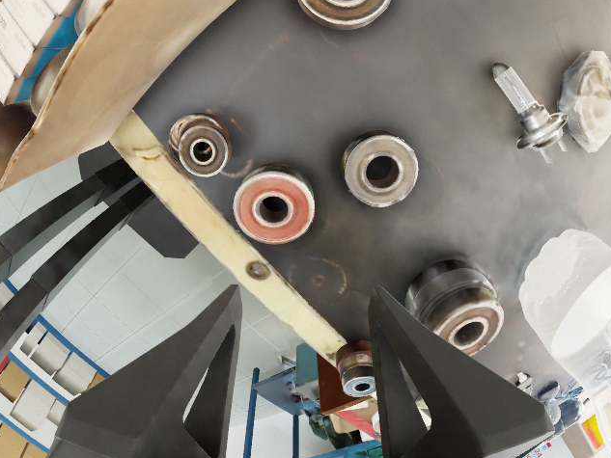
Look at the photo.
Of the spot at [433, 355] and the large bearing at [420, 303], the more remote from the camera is the large bearing at [420, 303].
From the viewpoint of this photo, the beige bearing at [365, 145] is 12.5 cm away.
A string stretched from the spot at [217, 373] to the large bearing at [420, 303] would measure 11.1 cm.
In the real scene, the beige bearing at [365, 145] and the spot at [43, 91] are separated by 13.6 cm, point to point.
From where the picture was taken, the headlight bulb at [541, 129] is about 10.8 cm away.
